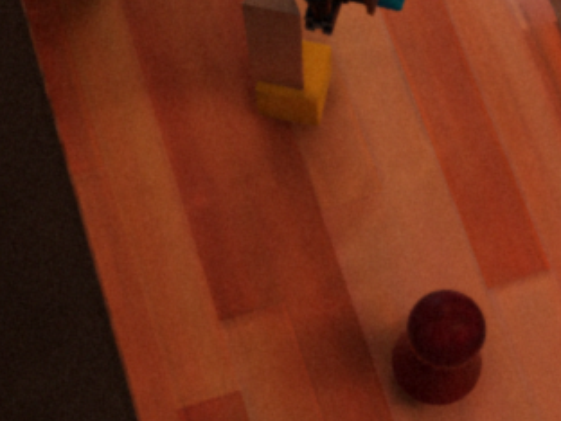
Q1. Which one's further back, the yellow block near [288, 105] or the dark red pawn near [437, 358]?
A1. yellow block

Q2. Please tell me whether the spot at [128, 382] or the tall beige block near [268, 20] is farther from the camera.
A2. tall beige block near [268, 20]

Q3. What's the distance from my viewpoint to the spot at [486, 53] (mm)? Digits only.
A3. 659

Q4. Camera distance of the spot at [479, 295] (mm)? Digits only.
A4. 619

